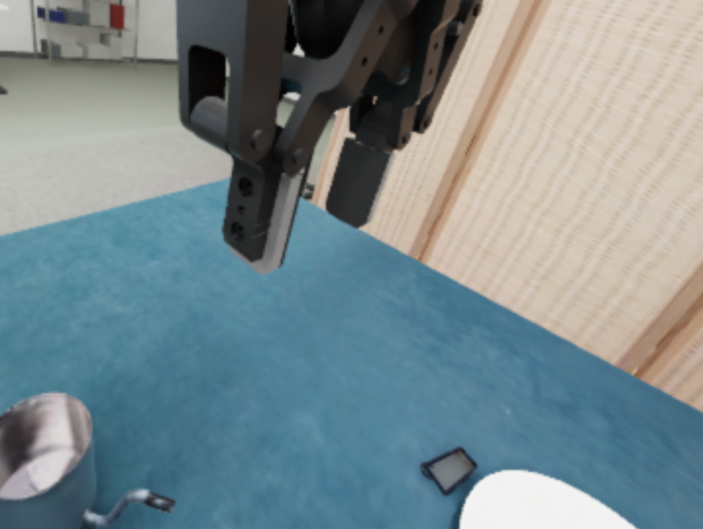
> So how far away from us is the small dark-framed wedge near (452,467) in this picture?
~42.5 cm.
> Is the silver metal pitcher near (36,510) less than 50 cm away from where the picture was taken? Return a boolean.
True
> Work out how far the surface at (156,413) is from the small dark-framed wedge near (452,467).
~28.4 cm.
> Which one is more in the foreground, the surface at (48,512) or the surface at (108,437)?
The surface at (48,512).
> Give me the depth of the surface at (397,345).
~54.2 cm.
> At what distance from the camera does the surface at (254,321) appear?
~47.8 cm.
